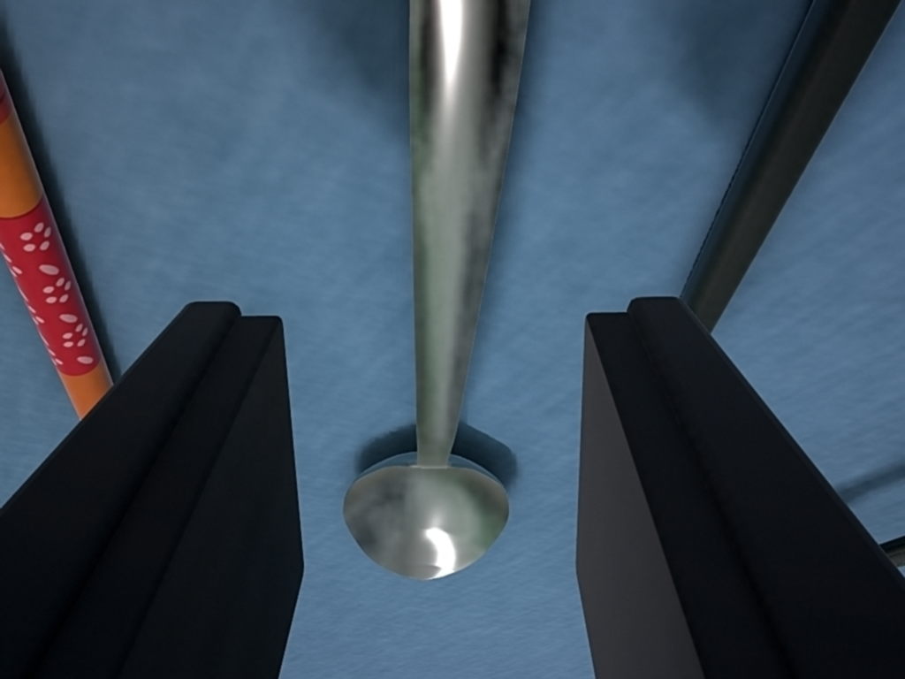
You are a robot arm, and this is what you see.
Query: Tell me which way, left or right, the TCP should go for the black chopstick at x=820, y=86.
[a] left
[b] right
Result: [b]
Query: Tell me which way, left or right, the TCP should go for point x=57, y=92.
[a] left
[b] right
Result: [a]
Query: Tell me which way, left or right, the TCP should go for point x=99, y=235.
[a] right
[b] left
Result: [b]
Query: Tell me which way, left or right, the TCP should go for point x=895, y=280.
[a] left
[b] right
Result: [b]
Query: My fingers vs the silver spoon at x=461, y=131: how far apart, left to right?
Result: 0.2 cm to the right
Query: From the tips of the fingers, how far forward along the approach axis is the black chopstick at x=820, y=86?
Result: 1.5 cm
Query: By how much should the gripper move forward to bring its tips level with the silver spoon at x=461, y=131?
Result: 0.9 cm
